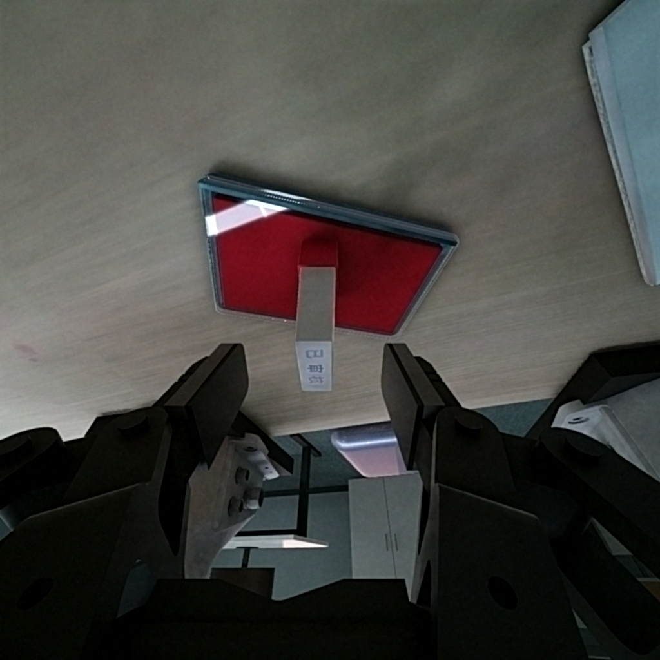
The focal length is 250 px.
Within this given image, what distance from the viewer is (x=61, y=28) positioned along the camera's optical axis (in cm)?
8.5

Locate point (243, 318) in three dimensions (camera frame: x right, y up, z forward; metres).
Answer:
(-0.062, 0.008, 0.183)

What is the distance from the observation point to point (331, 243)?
0.414 ft

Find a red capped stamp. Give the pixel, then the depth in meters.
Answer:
[317,293], 0.102 meters

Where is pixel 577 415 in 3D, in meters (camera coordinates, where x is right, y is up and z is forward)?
(0.226, -0.078, 0.232)

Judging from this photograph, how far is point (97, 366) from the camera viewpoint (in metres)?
0.226

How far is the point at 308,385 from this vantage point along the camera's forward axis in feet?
0.348

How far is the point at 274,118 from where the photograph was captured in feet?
0.333

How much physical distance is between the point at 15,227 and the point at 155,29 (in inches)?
5.00

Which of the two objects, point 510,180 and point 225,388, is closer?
point 225,388

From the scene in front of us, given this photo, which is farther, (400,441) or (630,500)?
(400,441)

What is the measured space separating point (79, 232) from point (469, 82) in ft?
0.637

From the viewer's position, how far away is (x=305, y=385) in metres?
0.106

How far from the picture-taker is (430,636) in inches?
1.02

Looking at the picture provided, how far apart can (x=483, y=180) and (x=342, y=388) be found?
0.638 ft

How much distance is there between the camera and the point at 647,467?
18.9cm

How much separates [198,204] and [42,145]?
62 mm

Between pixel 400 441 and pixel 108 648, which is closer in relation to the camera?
pixel 108 648
